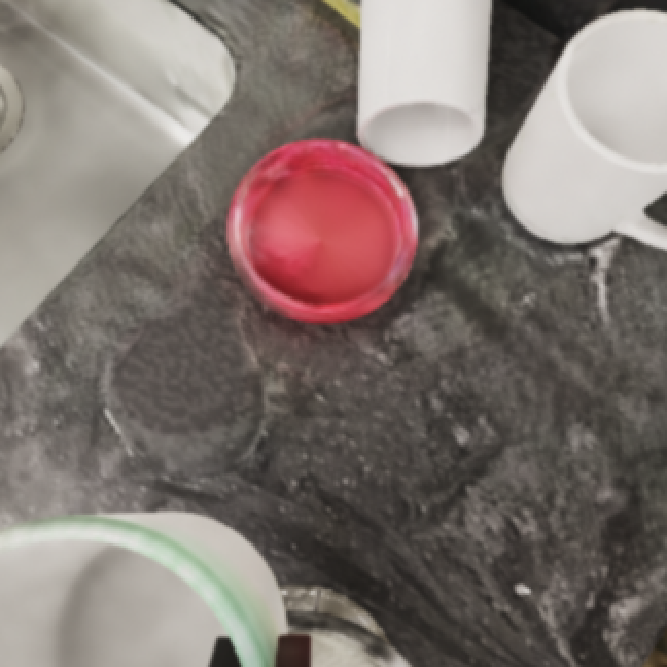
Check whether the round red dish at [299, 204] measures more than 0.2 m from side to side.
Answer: no
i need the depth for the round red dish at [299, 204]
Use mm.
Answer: approx. 335 mm
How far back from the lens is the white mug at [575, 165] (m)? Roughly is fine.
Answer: approx. 0.27 m
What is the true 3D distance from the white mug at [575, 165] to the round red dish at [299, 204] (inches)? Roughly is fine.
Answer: approx. 6 in
